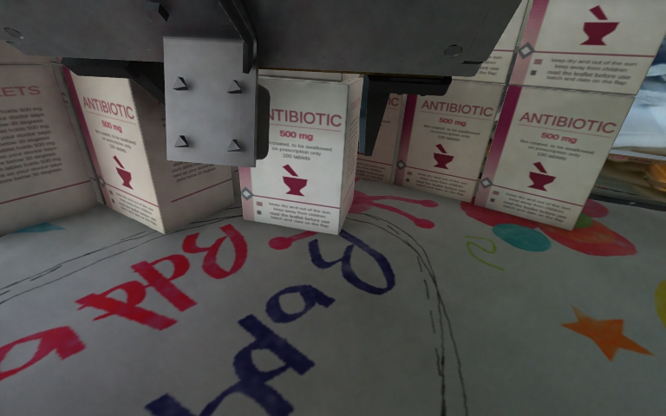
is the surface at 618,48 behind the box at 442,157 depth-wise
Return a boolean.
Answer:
False
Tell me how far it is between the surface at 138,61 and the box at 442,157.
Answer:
21.6 cm
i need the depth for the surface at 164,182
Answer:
18.1 cm
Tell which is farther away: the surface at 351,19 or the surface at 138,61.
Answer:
The surface at 138,61
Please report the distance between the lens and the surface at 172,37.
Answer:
8.4 cm
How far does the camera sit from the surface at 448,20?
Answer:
7.1 cm
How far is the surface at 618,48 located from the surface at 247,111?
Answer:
22.1 cm
